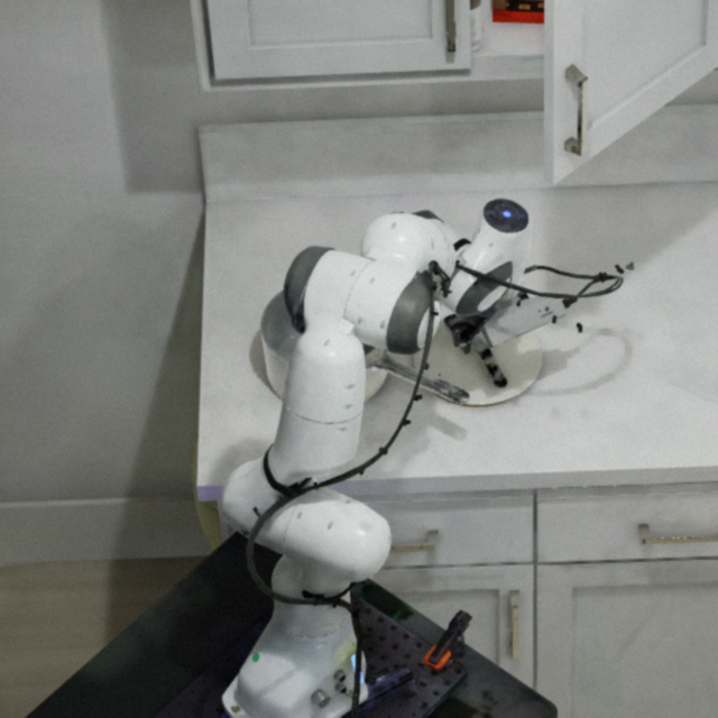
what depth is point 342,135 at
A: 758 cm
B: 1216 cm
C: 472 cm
C
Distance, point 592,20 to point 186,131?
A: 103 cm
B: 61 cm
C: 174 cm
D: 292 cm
A
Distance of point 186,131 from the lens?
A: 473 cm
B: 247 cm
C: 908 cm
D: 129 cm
A
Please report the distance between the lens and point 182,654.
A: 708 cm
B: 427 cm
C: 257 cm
B
